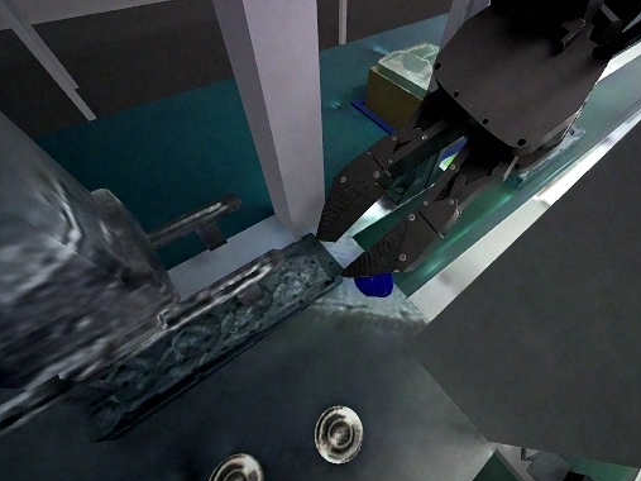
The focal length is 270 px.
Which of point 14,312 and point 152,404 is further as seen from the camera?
point 152,404

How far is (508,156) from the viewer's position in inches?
5.82

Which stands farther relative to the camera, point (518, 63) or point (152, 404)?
point (152, 404)

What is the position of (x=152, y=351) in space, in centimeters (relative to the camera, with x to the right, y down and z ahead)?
(-12.6, 8.8, 21.8)

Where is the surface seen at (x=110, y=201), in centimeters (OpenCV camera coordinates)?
(-11.8, -2.0, 17.5)

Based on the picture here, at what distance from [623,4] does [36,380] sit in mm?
382

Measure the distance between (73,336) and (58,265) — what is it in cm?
4.3

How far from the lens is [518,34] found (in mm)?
135

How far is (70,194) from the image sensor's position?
13.9cm

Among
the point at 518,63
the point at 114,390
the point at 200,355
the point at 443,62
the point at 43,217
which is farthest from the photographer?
the point at 200,355

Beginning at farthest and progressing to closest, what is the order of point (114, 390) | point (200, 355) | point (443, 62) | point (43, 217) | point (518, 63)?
point (200, 355) → point (114, 390) → point (443, 62) → point (518, 63) → point (43, 217)

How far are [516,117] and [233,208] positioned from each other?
7.73 inches

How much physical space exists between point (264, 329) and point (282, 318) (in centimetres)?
1.6

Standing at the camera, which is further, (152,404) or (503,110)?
(152,404)

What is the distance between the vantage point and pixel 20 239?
10.6 centimetres

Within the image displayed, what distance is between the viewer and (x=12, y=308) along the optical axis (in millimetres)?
120

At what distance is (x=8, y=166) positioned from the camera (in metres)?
0.105

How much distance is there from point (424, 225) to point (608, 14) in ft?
0.407

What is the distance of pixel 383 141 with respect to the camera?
0.193 m

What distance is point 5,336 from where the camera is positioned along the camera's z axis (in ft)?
0.415

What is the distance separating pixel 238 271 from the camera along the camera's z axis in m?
0.189

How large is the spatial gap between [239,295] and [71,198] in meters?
0.099

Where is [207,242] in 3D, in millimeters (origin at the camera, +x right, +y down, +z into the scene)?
(-90, 4, 239)
